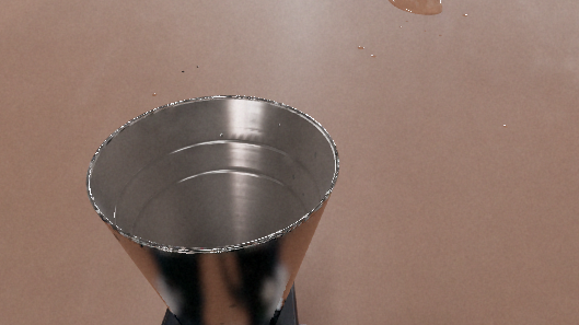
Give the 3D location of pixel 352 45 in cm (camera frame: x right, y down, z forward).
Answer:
(5.2, -9.6, 44.8)

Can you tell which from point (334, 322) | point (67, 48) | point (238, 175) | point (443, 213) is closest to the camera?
point (238, 175)

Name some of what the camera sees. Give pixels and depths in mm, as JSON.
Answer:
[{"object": "silver double jigger", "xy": [205, 188], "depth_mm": 128}]

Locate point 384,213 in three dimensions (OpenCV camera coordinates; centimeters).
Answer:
(5.1, 2.7, 29.3)

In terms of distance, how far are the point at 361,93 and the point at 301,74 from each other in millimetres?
48

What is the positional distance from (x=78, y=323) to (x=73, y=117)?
163 millimetres

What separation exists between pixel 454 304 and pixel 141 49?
30.3 cm

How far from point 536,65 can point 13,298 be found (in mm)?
397

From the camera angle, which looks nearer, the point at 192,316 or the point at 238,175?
the point at 192,316

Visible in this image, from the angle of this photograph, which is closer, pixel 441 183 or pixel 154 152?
pixel 154 152

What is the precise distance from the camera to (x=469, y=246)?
10.93 inches

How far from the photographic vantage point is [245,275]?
3.63 inches

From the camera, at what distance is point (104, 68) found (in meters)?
0.400

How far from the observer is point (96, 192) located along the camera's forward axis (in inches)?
3.88

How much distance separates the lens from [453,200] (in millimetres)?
304

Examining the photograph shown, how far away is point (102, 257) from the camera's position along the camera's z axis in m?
0.258

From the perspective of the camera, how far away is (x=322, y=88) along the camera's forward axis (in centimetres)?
39.2

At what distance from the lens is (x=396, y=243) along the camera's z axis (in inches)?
10.88
